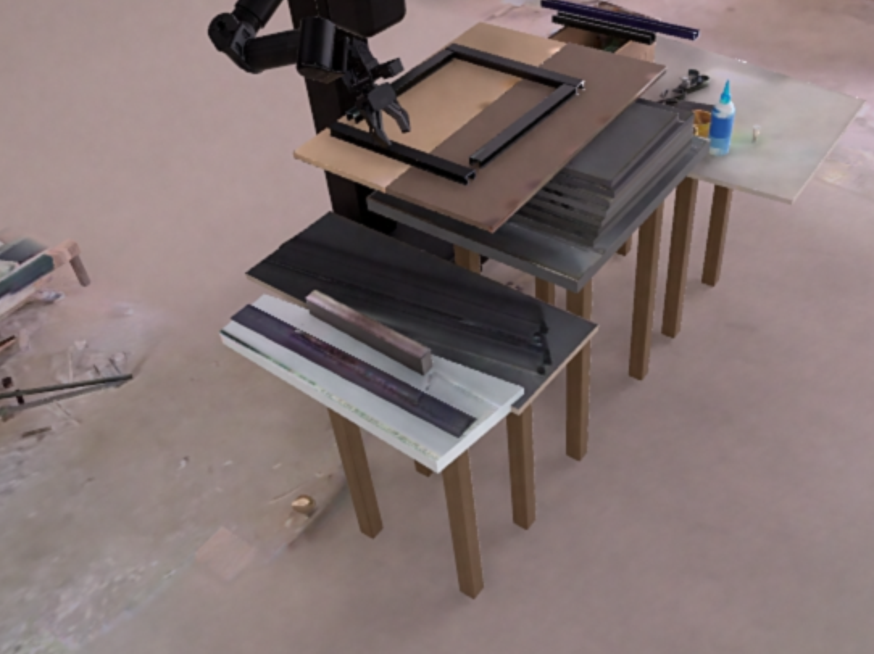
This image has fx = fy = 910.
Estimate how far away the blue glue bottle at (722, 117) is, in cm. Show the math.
Physical size ≈ 16.5 cm
Edge pixels: (717, 156), (725, 96)
Apparent size = sqrt((725 - 717)^2 + (156 - 96)^2) = 61 px
Distance from the camera = focal length * physical size / apparent size = 910 * 16.5 / 61 = 246.1 cm
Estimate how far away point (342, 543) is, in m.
2.565
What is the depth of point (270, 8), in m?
2.210
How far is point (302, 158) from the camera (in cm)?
225.3
